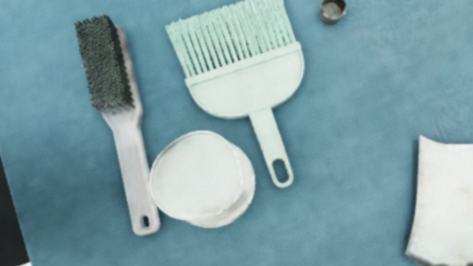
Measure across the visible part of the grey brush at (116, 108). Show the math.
Physical size ≈ 20.5 cm
Endpoints: (96, 17), (144, 234)
Apparent size = √((144 - 96)² + (234 - 17)²) = 222 px
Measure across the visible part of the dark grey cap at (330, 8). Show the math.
Physical size ≈ 2.5 cm
Endpoints: (320, 4), (343, 15)
Apparent size = √((343 - 320)² + (15 - 4)²) = 25 px
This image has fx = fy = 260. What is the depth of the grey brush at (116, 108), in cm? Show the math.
Distance from the camera = focal length · physical size / apparent size = 260 · 20.5 / 222 = 24.0 cm
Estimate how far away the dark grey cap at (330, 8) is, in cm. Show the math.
Distance from the camera = focal length · physical size / apparent size = 260 · 2.5 / 25 = 26.0 cm
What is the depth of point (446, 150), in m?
0.252
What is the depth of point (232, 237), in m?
0.256
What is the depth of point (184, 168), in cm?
17.0
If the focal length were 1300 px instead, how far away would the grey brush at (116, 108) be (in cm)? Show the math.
Distance from the camera = focal length · physical size / apparent size = 1300 · 20.5 / 222 = 120.0 cm
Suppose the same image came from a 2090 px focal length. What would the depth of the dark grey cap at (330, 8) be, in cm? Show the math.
Distance from the camera = focal length · physical size / apparent size = 2090 · 2.5 / 25 = 209.0 cm
